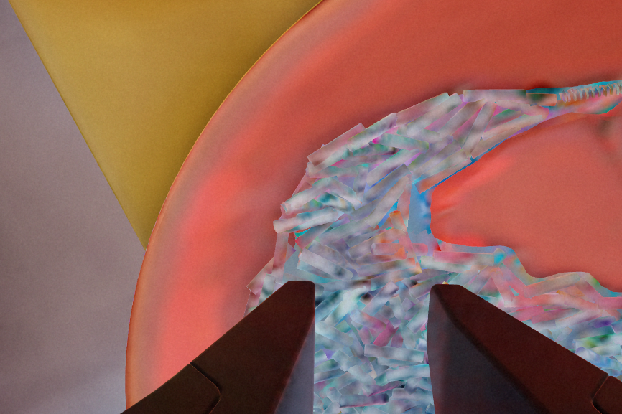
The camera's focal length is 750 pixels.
left or right from the jaws to the steel spring near x=565, y=98: Right.
axial distance tip to the steel spring near x=565, y=98: 5.3 cm.
forward distance from fingertips along the tool axis to point x=568, y=330: 4.6 cm.
